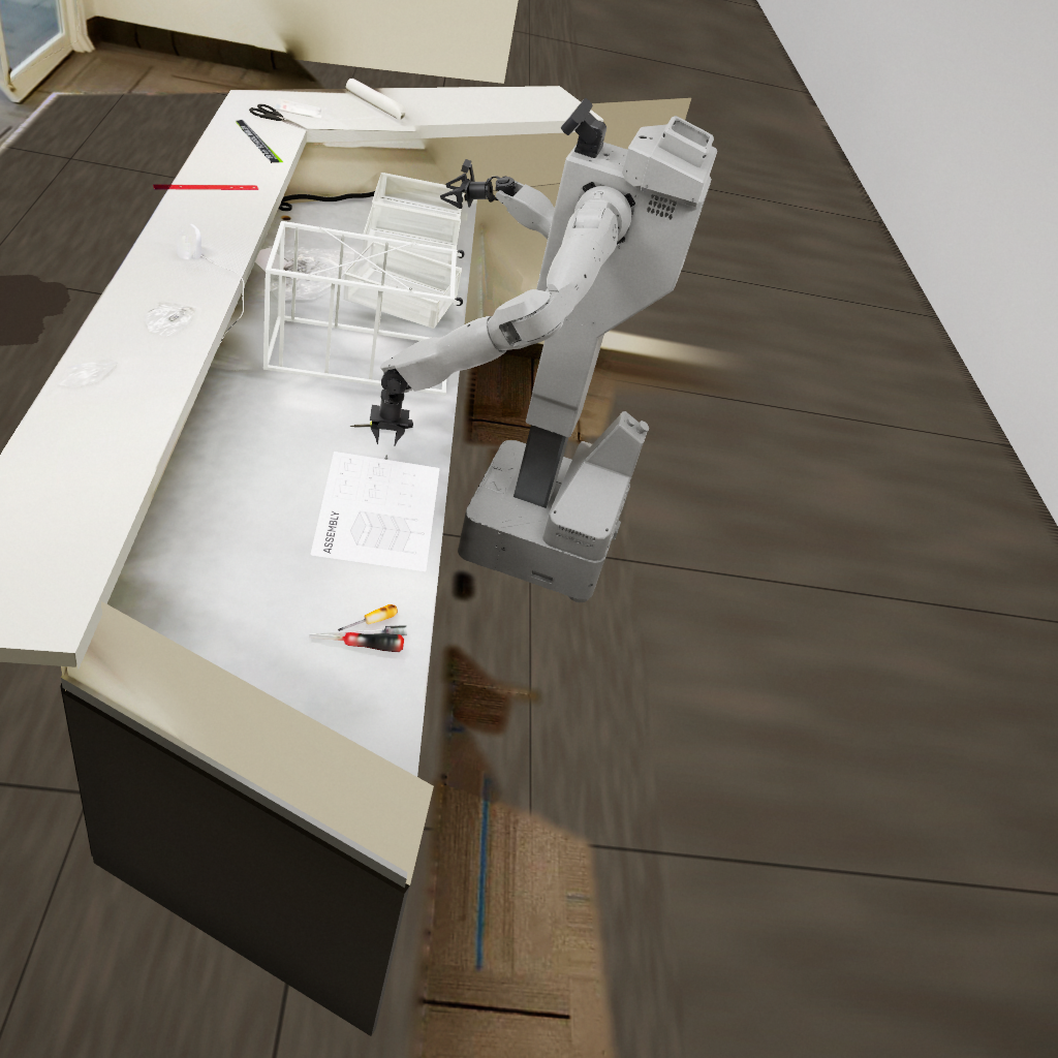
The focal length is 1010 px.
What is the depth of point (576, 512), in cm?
332.2
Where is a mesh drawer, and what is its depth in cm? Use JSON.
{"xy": [413, 190], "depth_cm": 389.2}
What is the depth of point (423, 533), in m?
2.59
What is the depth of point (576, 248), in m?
2.49
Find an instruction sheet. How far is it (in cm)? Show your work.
Location: (370, 502)
Opposite edges: (322, 503), (432, 519)
Span in the image = √((432 − 322)² + (519 − 503)²) = 111 px
Physical span ≈ 28.6 cm
Distance from the camera = focal length × physical span ÷ span in the image = 1010 × 28.6 ÷ 111 = 260.2 cm
